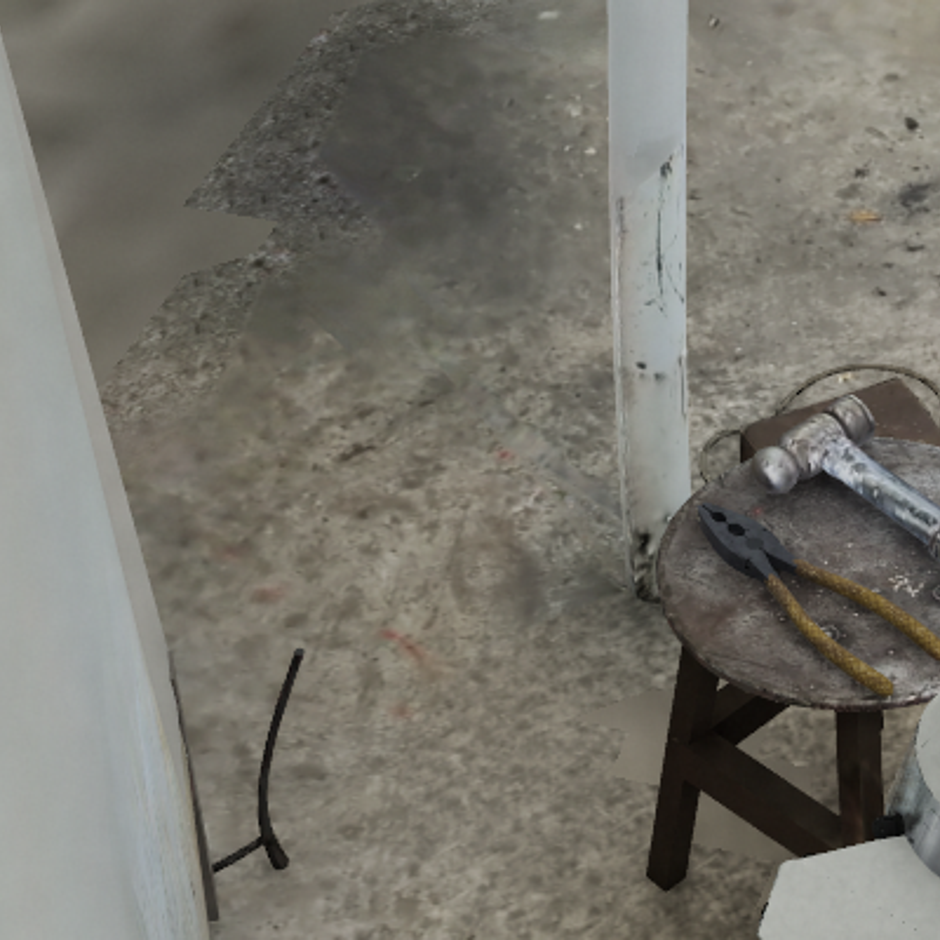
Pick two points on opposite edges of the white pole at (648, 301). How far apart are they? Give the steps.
Real size ≈ 4.9 cm
Edges: (611, 302), (686, 301)
Size in the image = sqrt((686 - 611)^2 + (302 - 301)^2) = 75 px
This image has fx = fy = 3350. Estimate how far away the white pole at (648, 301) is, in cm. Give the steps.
Distance = focal length * real size / size in the image = 3350 * 4.9 / 75 = 218.9 cm
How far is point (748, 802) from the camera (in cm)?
204.0
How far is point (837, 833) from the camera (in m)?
2.001
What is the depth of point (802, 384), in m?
2.562
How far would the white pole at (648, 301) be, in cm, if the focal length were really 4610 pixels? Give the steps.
Distance = focal length * real size / size in the image = 4610 * 4.9 / 75 = 301.2 cm
